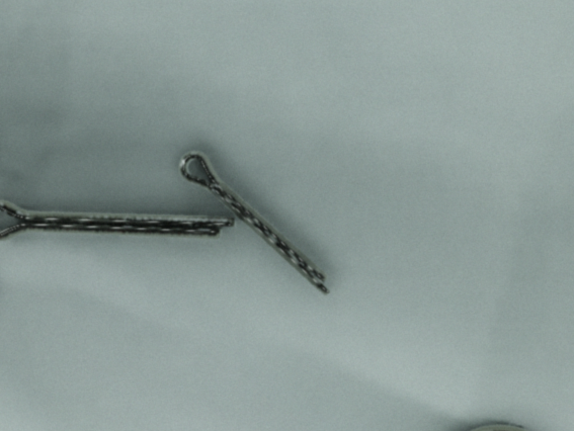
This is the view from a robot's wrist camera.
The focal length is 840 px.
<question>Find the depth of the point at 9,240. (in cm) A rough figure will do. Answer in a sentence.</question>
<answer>The z-distance from the camera to the point at 9,240 is 17cm.</answer>
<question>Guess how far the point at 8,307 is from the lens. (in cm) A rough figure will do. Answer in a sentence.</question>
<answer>From the viewpoint of this photo, the point at 8,307 is 17cm away.</answer>
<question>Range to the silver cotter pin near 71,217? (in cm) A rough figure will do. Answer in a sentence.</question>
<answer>Looking through the camera, the silver cotter pin near 71,217 is about 17cm away.</answer>
